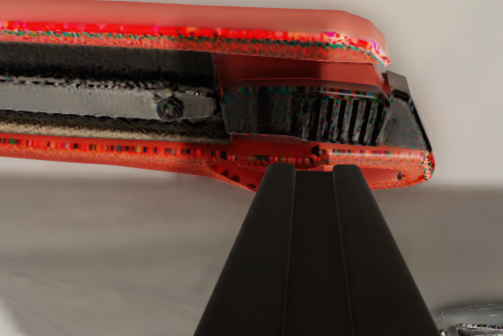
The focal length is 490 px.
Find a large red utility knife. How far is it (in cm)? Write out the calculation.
Position in the image: (38, 87)
Edge pixels: (136, 167), (143, 1)
Span in the image = √((143 − 136)² + (167 − 1)²) = 166 px
Physical span ≈ 3.5 cm
Distance = focal length × physical span ÷ span in the image = 490 × 3.5 ÷ 166 = 10.3 cm
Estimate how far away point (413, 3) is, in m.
0.095
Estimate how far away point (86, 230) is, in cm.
14.4
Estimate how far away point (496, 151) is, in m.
0.120
